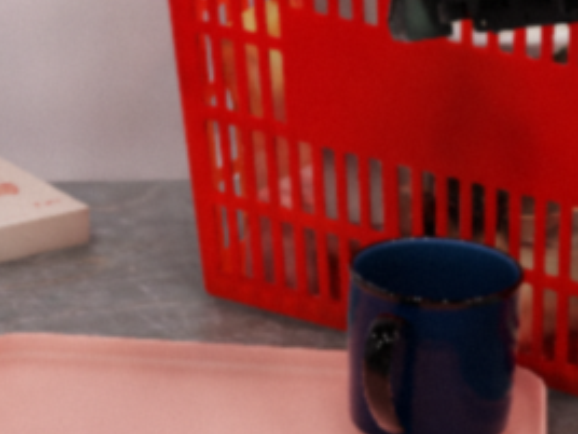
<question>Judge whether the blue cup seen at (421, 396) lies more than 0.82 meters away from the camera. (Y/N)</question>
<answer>Y</answer>
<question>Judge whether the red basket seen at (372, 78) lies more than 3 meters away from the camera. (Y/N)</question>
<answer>N</answer>
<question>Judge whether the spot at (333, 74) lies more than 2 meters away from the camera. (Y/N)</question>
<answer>N</answer>
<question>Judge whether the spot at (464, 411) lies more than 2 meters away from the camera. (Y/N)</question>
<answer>N</answer>
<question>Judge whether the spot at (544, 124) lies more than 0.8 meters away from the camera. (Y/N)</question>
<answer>Y</answer>
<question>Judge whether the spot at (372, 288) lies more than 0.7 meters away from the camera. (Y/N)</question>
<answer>Y</answer>
